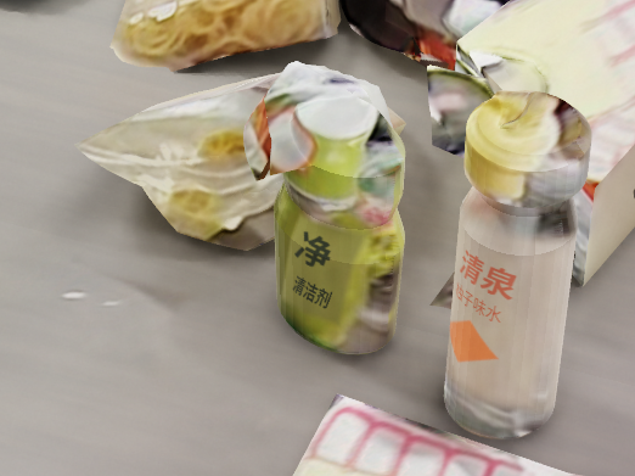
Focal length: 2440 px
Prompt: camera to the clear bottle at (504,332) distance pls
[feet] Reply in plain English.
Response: In camera coordinates, the clear bottle at (504,332) has a depth of 4.3 feet.

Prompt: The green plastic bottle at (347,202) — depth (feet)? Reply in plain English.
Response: In this image, the depth of the green plastic bottle at (347,202) is roughly 4.4 feet.

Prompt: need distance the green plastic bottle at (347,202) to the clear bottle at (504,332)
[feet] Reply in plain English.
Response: As the crow flies, the green plastic bottle at (347,202) to the clear bottle at (504,332) is 0.4 feet.

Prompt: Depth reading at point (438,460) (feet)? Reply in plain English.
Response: The depth of point (438,460) is 4.4 feet.

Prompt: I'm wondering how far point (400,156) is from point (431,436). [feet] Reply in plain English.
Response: The distance separating point (431,436) and point (400,156) is roughly 0.5 feet.

